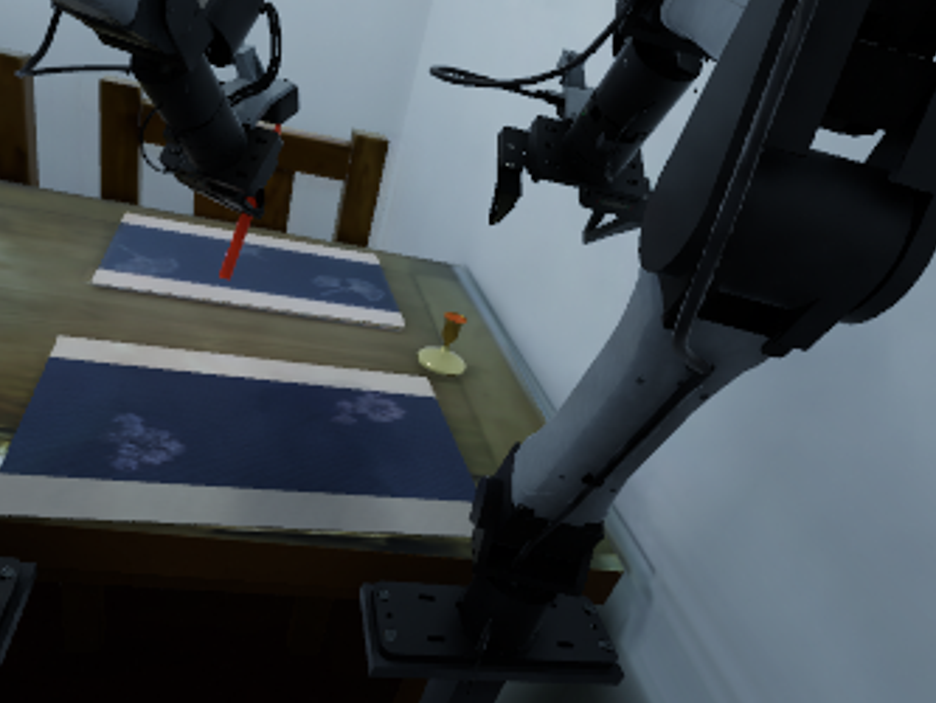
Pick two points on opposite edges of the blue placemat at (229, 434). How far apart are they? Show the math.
Physical size ≈ 45.1 cm
Endpoints: (20, 425), (458, 445)
Size in pixels = √((458 - 20)² + (445 - 425)²) = 438 px
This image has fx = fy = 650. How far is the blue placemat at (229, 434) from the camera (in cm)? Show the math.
Depth = focal length × physical size / size in pixels = 650 × 45.1 / 438 = 66.9 cm
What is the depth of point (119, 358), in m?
0.742
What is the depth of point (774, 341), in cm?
28.8
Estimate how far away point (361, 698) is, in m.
1.320
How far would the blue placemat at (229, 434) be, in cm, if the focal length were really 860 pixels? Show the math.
Depth = focal length × physical size / size in pixels = 860 × 45.1 / 438 = 88.6 cm
